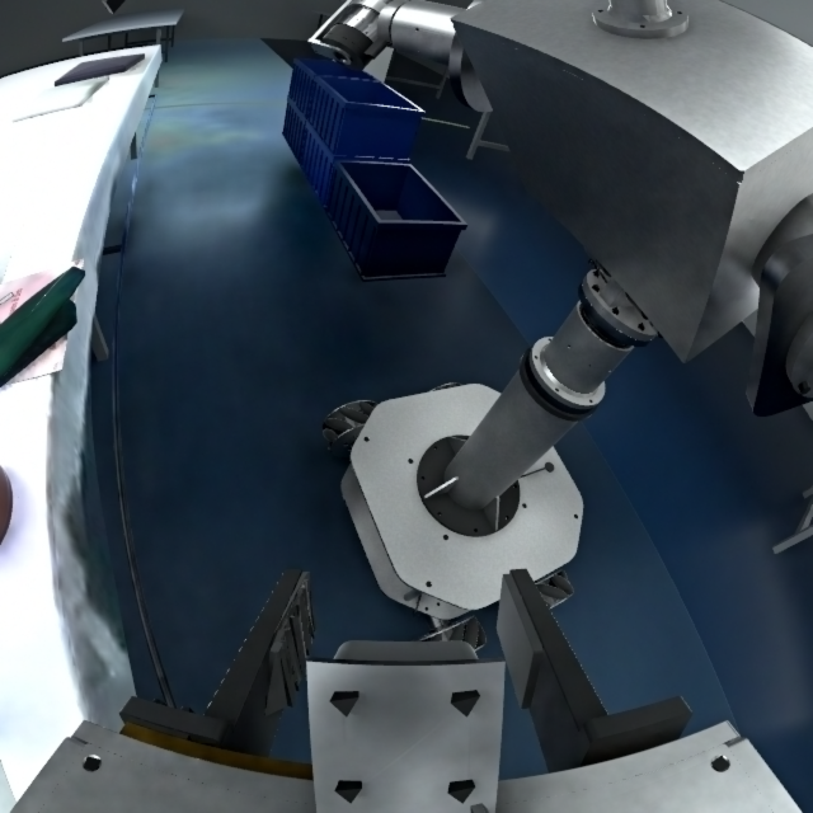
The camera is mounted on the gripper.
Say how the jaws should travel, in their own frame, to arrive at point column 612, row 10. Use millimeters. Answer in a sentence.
Go 136 millimeters to the right, 329 millimeters up and 68 millimeters forward.
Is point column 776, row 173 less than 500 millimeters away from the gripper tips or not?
Yes
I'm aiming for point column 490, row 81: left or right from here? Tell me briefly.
Right, I think.
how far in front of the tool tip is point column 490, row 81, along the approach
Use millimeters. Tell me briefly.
Still 206 millimeters.
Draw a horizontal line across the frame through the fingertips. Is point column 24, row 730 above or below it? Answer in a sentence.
In the frame, point column 24, row 730 is below the fingertips.
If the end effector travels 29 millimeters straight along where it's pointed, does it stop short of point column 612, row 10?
Yes
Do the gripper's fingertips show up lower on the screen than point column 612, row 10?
Yes.
